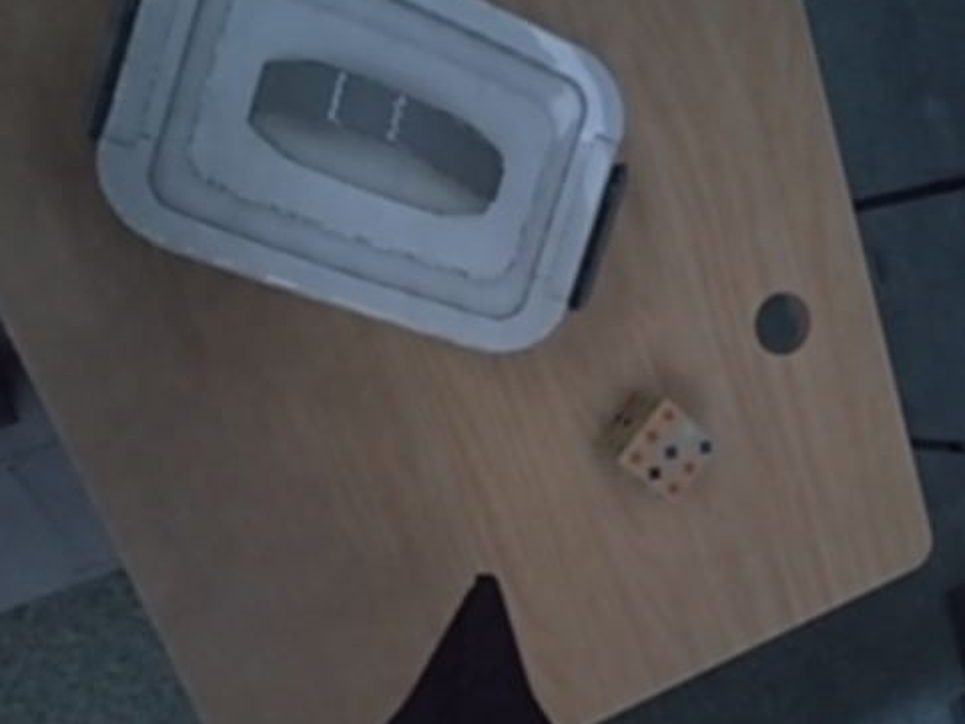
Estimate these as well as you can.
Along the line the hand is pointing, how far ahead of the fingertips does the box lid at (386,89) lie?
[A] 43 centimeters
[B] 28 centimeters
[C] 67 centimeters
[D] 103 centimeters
B
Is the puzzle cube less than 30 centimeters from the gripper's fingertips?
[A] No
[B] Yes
A
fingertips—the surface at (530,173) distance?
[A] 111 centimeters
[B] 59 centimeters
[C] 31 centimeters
C
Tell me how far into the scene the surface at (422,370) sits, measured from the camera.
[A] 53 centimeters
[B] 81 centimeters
A
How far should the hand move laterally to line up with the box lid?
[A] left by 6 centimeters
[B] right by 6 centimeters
A
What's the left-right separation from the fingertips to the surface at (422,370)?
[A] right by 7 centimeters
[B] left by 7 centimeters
B
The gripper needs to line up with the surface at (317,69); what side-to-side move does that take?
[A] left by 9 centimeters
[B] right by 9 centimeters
A
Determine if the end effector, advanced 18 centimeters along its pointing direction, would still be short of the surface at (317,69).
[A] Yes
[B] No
A
